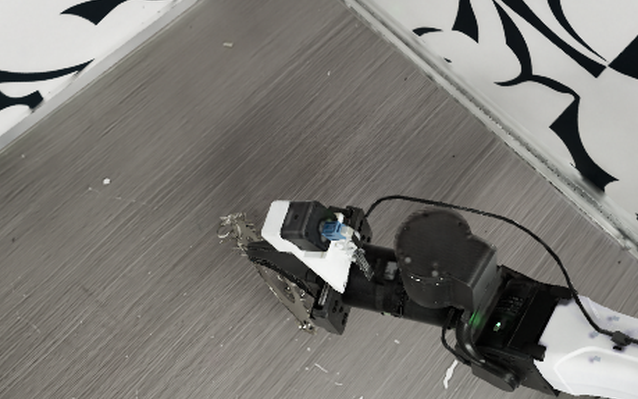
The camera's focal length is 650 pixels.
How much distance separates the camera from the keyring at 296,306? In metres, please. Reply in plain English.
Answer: The scene depth at the keyring at 296,306 is 0.677 metres.
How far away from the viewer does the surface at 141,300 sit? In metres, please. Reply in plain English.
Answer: The camera is separated from the surface at 141,300 by 0.739 metres.
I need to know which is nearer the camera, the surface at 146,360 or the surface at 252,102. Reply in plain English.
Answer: Of the surface at 146,360 and the surface at 252,102, the camera is closer to the surface at 146,360.
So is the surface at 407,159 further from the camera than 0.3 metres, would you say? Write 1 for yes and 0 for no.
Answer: 1
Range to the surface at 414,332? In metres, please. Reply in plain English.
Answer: The surface at 414,332 sits 0.755 metres from the camera.
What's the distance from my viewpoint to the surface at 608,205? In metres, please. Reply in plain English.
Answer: The surface at 608,205 is at a depth of 0.883 metres.
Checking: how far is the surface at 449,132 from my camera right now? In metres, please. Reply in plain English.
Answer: The surface at 449,132 has a depth from the camera of 0.853 metres.
